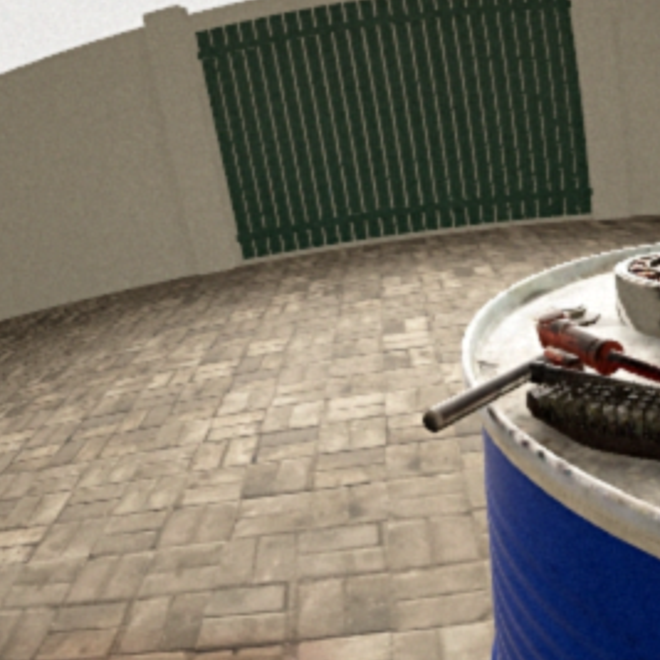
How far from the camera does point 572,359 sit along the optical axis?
384 mm

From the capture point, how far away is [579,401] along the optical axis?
0.353m

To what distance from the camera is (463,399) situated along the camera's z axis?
36.5cm

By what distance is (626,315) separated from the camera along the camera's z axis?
1.661 feet

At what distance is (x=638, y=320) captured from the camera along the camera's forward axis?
0.493 meters

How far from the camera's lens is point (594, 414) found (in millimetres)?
346
